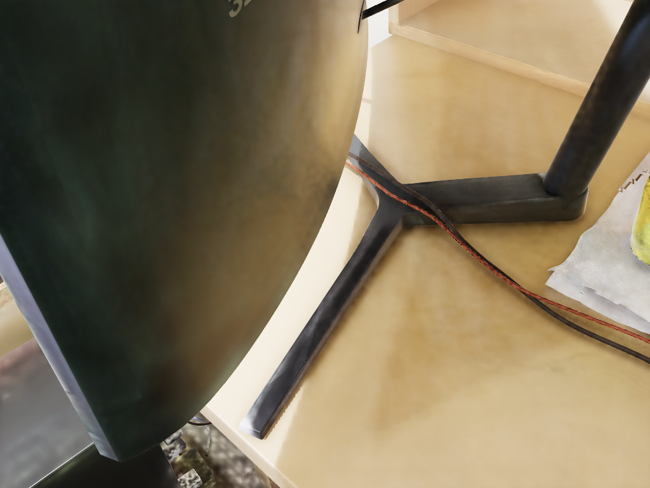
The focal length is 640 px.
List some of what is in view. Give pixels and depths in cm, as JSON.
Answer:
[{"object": "red cable", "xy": [400, 199], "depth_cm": 63.0}, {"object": "dark cable", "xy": [373, 166], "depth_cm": 68.1}]

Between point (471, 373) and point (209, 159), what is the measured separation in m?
0.322

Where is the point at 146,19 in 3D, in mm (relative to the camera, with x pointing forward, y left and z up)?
(203, 57, 72)

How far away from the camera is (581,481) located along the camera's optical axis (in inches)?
17.17

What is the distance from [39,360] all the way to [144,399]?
738 millimetres

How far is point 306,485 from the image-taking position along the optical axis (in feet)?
1.477

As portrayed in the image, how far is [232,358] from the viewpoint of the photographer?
14.54 inches

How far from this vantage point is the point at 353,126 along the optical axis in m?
0.537

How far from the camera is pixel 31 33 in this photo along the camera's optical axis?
0.175 m

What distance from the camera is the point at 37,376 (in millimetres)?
938

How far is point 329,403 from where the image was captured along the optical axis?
1.632 ft

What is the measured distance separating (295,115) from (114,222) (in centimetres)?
13.7

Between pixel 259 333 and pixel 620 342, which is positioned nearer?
pixel 259 333

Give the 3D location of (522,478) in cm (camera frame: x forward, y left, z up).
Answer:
(44.1, -13.7, -16.2)

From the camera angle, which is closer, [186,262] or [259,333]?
[186,262]

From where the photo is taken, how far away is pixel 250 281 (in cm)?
35.8

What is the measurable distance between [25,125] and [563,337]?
1.490 feet
